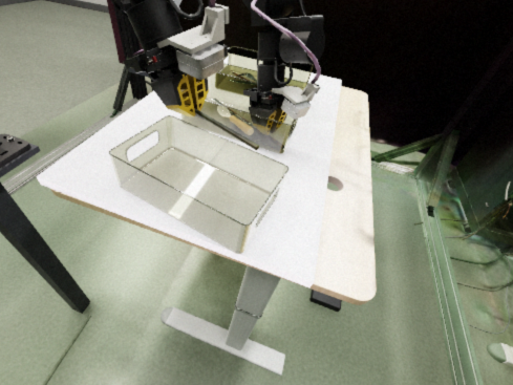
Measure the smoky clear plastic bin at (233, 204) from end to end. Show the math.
Actual span ~ 27.4 cm
Edge pixels: (133, 136), (268, 213)
Span in the image = sqrt((268 - 133)**2 + (213 - 136)**2) = 155 px
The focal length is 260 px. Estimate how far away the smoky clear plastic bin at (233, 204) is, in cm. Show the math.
Distance = focal length * actual span / span in the image = 260 * 27.4 / 155 = 46.0 cm
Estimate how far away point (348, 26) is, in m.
1.493
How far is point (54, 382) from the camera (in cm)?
75.1
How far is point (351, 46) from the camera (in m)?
1.537
